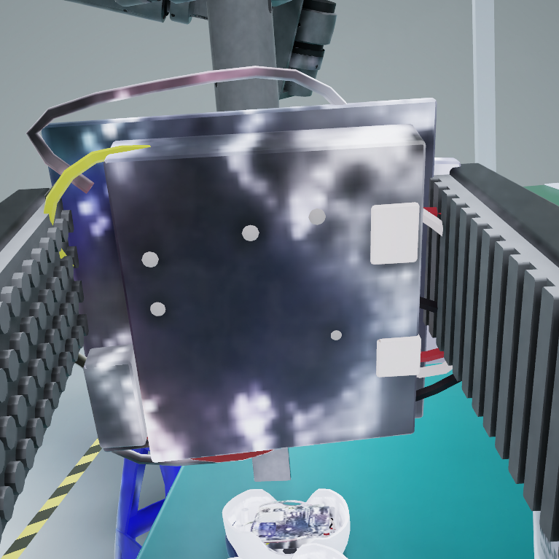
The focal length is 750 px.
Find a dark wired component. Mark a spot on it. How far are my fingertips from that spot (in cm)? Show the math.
Where the fingertips would meet: at (252, 256), depth ≈ 10.8 cm
Dark wired component: at (221, 310), depth ≈ 9.9 cm
Ahead = object depth - fingertip depth = 9.9 - 10.8 = -0.9 cm
Right of the fingertips ≈ -0.4 cm
Down from the fingertips ≈ 0.7 cm
Distance = √(ahead² + right² + down²) = √((-0.9)² + (-0.4)² + 0.7²) = 1.2 cm
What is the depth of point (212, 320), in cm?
9.9
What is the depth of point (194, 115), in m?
0.098
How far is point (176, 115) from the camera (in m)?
0.098
